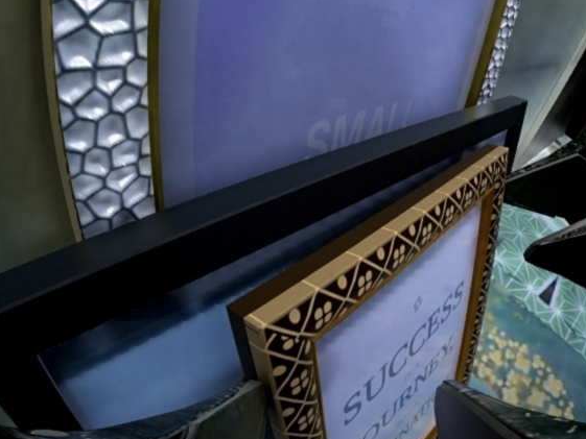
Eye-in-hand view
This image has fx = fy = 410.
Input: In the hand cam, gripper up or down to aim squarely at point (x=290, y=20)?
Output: Up.
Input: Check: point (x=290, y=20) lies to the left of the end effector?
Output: Yes.
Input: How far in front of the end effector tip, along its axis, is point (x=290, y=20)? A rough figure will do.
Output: 0.05 metres.
